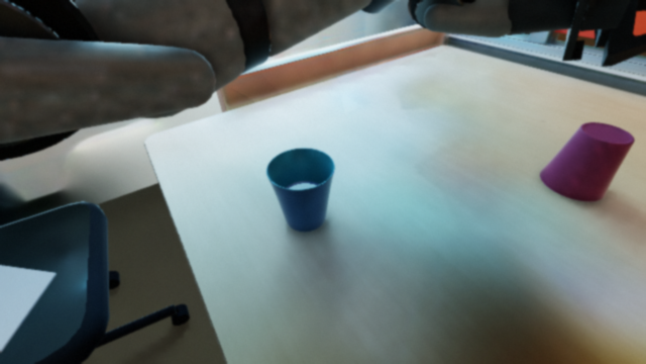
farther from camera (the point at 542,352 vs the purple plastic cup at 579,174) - The purple plastic cup at 579,174.
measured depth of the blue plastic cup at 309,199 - 30cm.
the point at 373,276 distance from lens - 30cm.
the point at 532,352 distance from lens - 24cm.
